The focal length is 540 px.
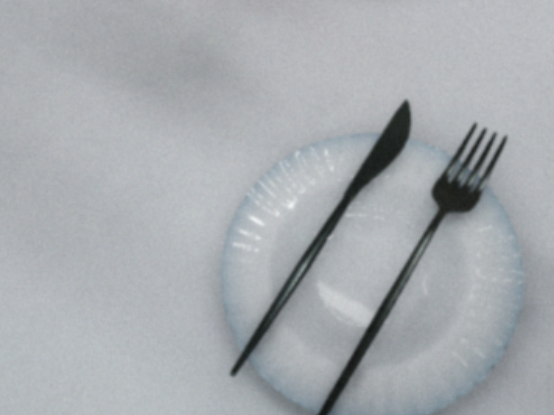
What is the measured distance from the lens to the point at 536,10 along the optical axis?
424 millimetres

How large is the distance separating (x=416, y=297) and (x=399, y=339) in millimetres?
30

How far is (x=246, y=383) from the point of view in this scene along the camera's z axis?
0.342 m

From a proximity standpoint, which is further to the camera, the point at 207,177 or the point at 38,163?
the point at 38,163

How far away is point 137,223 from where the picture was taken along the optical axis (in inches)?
15.88

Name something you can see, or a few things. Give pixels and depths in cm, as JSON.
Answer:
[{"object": "dark thin utensil", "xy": [455, 201], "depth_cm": 32.5}]

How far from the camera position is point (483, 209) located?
0.327m

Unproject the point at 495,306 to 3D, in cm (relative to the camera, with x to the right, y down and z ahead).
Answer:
(12.5, 5.7, 30.3)

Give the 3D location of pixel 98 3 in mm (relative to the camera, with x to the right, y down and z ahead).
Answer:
(-169, -194, 510)

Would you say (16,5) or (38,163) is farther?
(16,5)

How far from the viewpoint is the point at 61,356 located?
1.216 feet

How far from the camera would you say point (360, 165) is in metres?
0.357

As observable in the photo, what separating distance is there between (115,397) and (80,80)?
271 mm

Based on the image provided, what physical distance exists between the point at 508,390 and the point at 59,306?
0.981ft

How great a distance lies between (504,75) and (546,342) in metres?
0.202

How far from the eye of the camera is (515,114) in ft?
1.272

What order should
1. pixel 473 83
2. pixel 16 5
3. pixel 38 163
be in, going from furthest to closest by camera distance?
pixel 16 5 > pixel 38 163 > pixel 473 83

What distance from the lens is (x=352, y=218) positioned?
368mm
